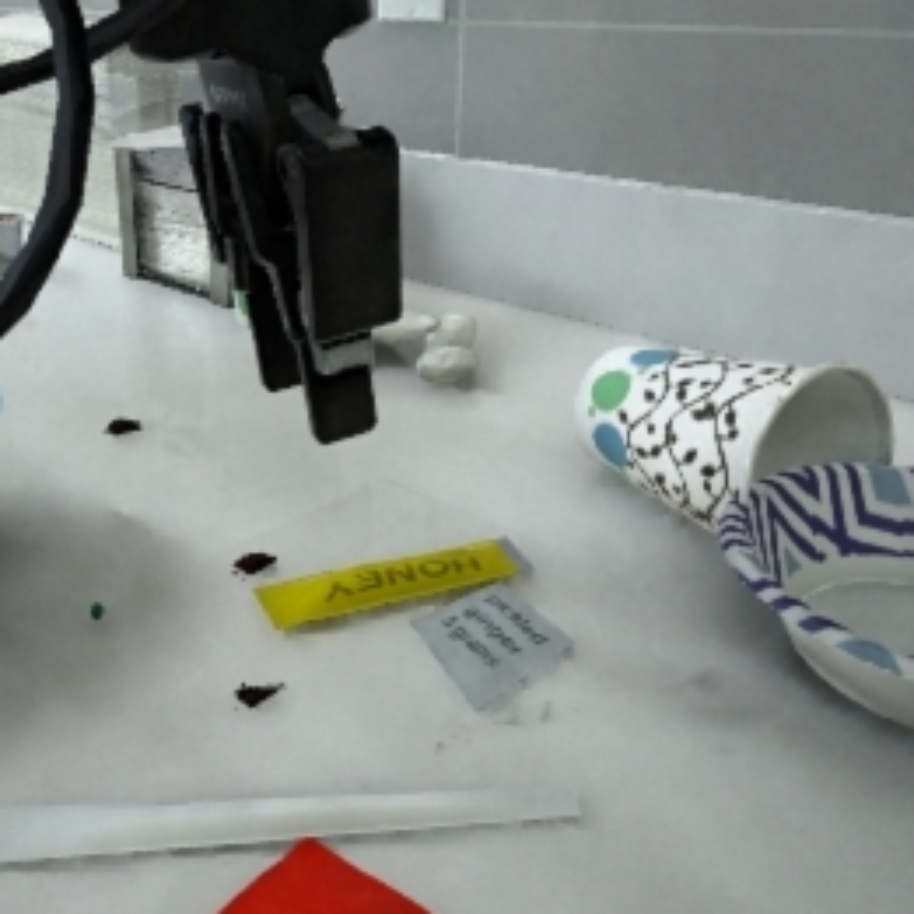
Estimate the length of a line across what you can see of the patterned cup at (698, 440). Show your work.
Real size ~ 13.3 cm
Edges: (574, 431), (892, 454)
Apparent size = sqrt((892 - 574)**2 + (454 - 431)**2) = 319 px
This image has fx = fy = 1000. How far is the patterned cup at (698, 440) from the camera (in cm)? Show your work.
Distance from the camera = focal length * real size / apparent size = 1000 * 13.3 / 319 = 41.7 cm
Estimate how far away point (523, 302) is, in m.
0.752
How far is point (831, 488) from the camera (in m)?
0.398
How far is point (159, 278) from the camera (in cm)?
79.2
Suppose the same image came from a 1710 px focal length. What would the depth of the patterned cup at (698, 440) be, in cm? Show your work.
Distance from the camera = focal length * real size / apparent size = 1710 * 13.3 / 319 = 71.3 cm
